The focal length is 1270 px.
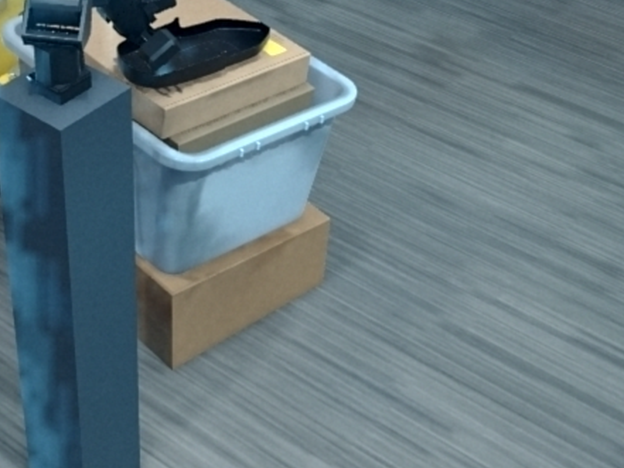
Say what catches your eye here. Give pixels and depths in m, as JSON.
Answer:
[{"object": "plastic box", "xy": [268, 180], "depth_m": 2.395}, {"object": "cardboard box", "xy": [285, 260], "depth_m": 2.558}]

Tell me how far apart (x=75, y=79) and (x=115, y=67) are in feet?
1.793

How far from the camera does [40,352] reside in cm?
200.7

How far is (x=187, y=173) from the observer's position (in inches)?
86.82

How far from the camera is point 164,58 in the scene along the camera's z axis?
2015mm

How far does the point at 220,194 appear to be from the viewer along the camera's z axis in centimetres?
230.9

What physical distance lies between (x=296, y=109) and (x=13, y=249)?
2.328 ft

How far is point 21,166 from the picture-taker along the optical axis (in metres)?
1.769

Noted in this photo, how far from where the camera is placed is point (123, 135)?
179.2 cm

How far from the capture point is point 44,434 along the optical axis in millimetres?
2141

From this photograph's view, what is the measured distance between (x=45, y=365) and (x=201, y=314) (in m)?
0.487

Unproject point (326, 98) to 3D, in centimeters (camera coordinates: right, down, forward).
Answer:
(2.7, -26.1, 245.3)

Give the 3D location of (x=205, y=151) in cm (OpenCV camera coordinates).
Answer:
(-18.2, -14.1, 218.0)

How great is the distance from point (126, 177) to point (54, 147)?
0.562 feet

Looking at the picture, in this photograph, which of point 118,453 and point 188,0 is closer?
point 118,453

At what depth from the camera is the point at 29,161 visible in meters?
1.752

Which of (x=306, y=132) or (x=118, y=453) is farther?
(x=306, y=132)

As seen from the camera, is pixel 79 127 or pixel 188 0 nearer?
pixel 79 127
